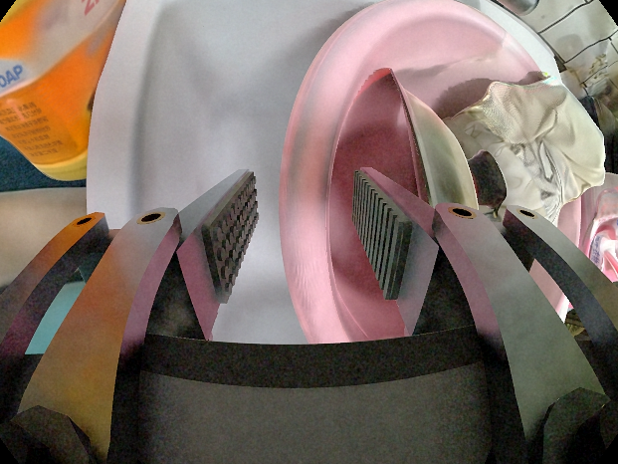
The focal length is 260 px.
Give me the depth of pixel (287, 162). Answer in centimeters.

Roughly 10.7 centimeters.

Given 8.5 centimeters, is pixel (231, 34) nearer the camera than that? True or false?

false

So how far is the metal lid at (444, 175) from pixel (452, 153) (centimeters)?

Roughly 2.4 centimeters in a straight line.

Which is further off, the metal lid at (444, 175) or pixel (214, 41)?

The more distant is pixel (214, 41).

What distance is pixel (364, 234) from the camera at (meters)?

It's roughly 0.086 meters from the lens.

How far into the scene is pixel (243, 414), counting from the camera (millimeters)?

Depth: 16 millimeters.

